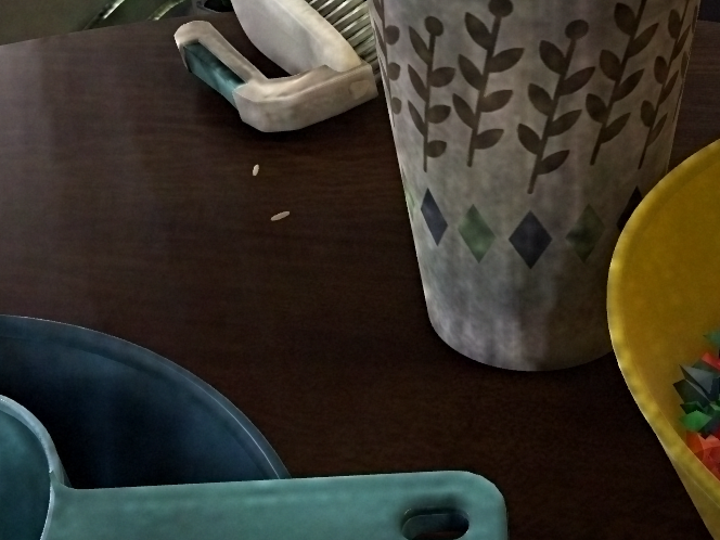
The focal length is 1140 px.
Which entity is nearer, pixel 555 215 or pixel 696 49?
pixel 555 215

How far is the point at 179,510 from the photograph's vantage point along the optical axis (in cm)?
17.7

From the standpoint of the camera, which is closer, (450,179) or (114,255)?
(450,179)

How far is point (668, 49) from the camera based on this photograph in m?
0.25

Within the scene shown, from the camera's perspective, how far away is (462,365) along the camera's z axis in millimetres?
308

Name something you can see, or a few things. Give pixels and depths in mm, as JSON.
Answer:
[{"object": "patterned tall paper cup", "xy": [501, 175], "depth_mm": 263}]

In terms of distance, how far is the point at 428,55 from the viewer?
252mm

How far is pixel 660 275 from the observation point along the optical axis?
241mm

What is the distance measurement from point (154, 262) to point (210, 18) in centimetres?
19.7

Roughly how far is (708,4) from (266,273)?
1.31m

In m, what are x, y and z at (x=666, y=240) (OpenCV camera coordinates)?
(0.066, -0.006, 0.245)

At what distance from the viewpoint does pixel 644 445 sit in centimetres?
27.8

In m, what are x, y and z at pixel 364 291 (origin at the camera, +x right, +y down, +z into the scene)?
(0.001, 0.006, 0.340)

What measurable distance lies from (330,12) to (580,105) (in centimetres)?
21.3

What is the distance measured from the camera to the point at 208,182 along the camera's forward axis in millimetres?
402

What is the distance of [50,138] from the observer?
0.44 metres

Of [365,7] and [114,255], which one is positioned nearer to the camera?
[114,255]

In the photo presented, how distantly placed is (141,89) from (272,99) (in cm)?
8.4
